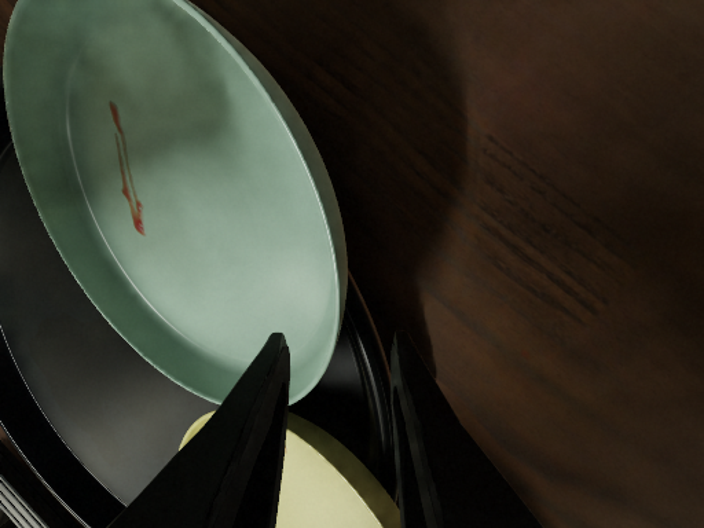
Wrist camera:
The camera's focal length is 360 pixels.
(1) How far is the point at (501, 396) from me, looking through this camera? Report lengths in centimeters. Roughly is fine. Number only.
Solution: 16
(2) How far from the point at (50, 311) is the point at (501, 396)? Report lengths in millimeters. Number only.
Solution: 306
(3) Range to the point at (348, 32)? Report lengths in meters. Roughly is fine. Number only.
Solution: 0.14
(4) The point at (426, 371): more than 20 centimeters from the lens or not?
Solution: No.
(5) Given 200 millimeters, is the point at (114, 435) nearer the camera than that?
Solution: No.
